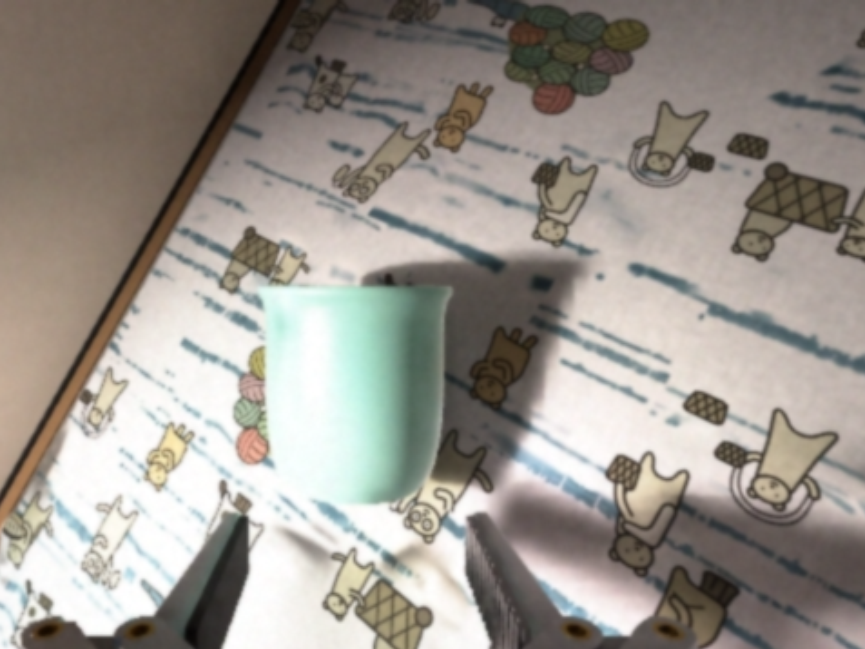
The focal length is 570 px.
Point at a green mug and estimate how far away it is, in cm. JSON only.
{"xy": [329, 381], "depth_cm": 22.0}
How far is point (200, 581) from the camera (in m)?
0.148
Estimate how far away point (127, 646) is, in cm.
11.5
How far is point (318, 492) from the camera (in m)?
0.230
